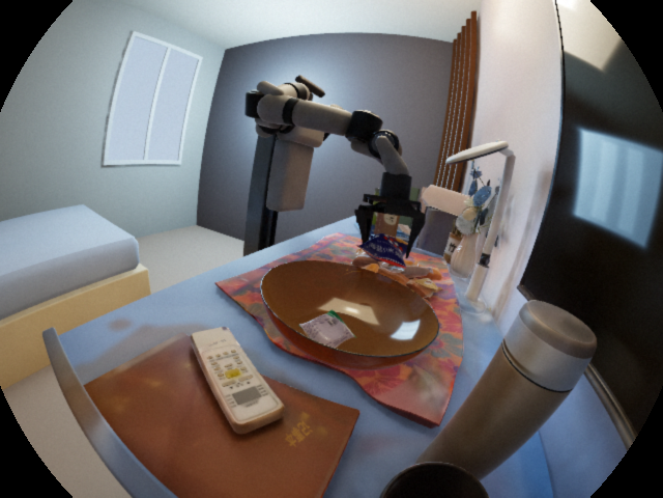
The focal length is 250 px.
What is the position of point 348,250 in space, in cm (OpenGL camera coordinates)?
(6.0, -0.5, -87.1)

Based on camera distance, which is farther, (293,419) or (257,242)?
(257,242)

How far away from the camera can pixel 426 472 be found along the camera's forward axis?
0.112m

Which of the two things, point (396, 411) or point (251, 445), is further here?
point (396, 411)

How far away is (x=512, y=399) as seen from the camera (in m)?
0.106

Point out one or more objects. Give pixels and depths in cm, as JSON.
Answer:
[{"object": "blue snack bag", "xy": [385, 247], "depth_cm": 42.7}, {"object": "brown bowl", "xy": [294, 297], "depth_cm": 43.2}, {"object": "thermos flask", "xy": [514, 416], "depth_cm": 10.2}, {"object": "white desk lamp", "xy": [476, 287], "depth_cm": 57.0}, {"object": "white remote control", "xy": [228, 366], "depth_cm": 23.1}]

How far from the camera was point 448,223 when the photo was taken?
1.060 meters

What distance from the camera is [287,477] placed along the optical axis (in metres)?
0.140

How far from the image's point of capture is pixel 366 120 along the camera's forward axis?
411 mm

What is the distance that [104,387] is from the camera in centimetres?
15.1

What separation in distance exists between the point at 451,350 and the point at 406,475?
1.033ft

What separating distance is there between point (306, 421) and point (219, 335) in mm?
150

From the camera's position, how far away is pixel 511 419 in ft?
0.338

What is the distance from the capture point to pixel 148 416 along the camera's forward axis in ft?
0.492

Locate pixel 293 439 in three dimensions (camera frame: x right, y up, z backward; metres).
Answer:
(-0.035, -0.178, -0.182)

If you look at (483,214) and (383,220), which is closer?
(483,214)

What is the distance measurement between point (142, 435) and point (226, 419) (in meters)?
0.087

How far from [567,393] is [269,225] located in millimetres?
1093
